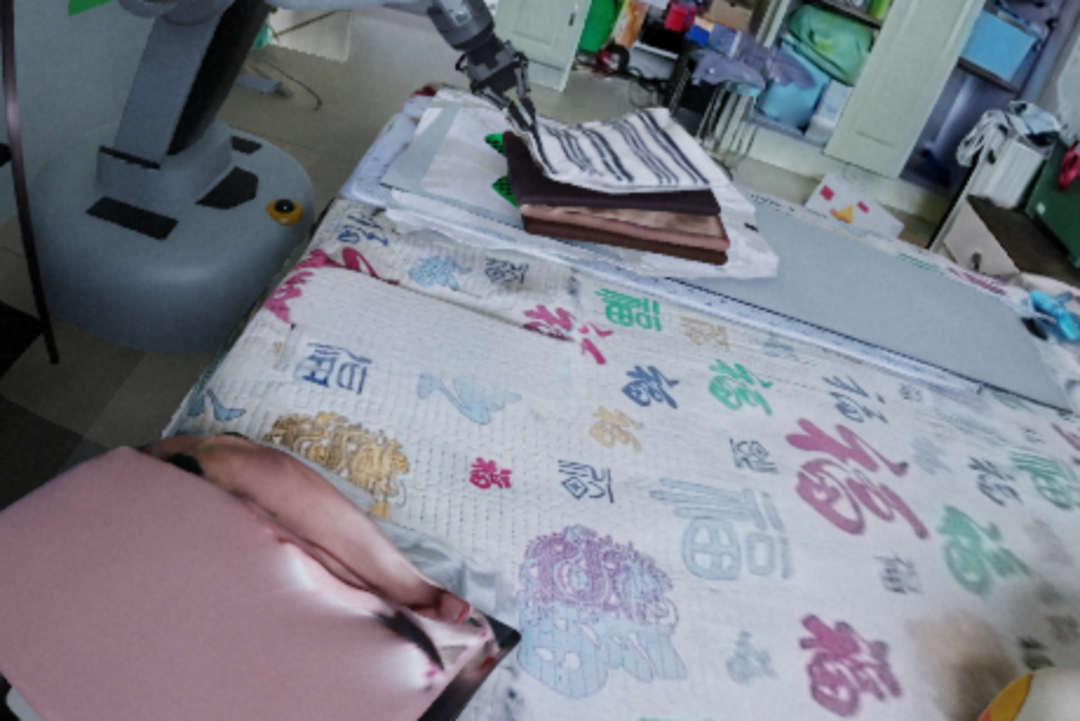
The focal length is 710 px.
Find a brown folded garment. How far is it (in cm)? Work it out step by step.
Location: (700, 245)
Edge pixels: (523, 224), (729, 242)
Size in the image = √((729 − 523)² + (242 − 224)²) = 207 px
Real size ≈ 32.0 cm
Depth = focal length × real size ÷ size in the image = 710 × 32.0 ÷ 207 = 109.8 cm
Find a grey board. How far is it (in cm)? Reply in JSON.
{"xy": [947, 315], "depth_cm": 133.4}
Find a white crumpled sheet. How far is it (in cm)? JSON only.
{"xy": [743, 224], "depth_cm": 132.6}
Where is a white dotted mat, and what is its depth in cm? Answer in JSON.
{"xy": [815, 332], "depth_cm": 110.4}
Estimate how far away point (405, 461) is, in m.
0.662
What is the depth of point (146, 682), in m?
0.306
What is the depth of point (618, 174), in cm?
105.8
